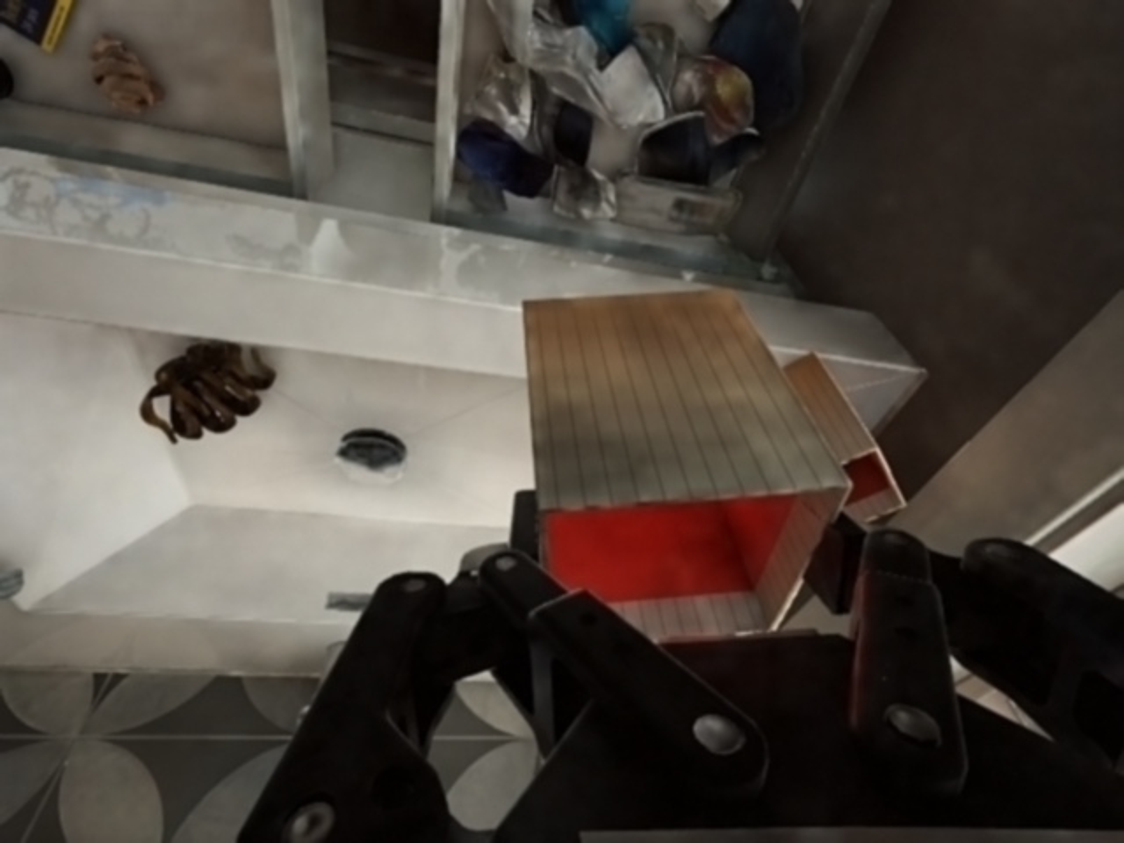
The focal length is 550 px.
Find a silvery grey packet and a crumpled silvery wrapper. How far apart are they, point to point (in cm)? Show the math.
Silvery grey packet: at (573, 195), depth ≈ 48.2 cm
Crumpled silvery wrapper: at (496, 88), depth ≈ 41.9 cm
Difference in the image plane ≈ 8.2 cm
Depth difference = 48.2 - 41.9 = 6.3 cm
Distance = sqrt(difference in the image plane^2 + depth difference^2) = sqrt(8.2^2 + 6.3^2) = 10.3 cm
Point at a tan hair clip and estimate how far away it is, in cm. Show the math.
Pixel: (136, 90)
Edges: (102, 94), (138, 62)
Size in the image = sqrt((138 - 102)^2 + (94 - 62)^2) = 48 px
True size ≈ 3.6 cm
Distance from the camera = focal length * true size / size in the image = 550 * 3.6 / 48 = 41.2 cm
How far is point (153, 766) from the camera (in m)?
0.520
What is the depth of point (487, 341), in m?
0.319
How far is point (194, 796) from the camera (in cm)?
51.1
